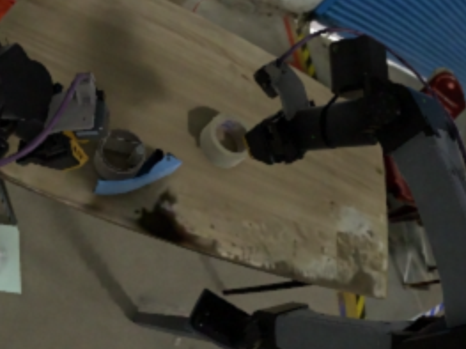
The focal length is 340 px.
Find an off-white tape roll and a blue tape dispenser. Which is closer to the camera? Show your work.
Off-white tape roll: pixel (209, 140), depth ≈ 66.0 cm
Blue tape dispenser: pixel (162, 167), depth ≈ 57.4 cm
Depths: 57.4 < 66.0
Closer to the camera: blue tape dispenser
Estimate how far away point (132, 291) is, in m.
1.20
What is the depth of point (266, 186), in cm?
72.9
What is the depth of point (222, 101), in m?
0.77
